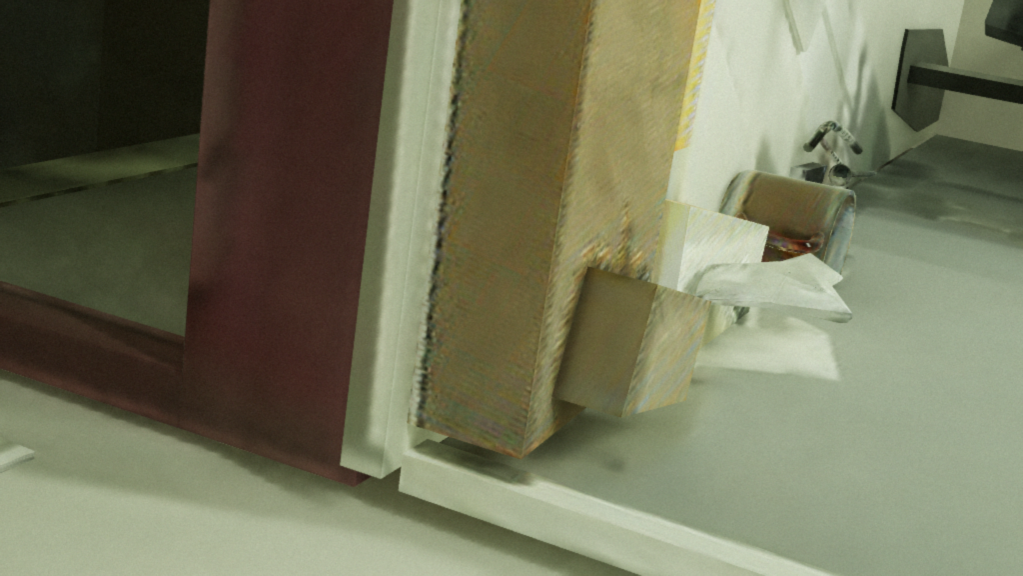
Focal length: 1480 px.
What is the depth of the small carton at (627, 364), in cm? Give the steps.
True size ≈ 8.1 cm
Edge pixels: (614, 414), (650, 283)
Size in the image = √((650 - 614)² + (414 - 283)²) = 136 px
Distance = focal length × true size / size in the image = 1480 × 8.1 / 136 = 88.1 cm
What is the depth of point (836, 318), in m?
1.065
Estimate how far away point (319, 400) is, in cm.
93.0
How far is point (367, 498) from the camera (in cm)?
94.5
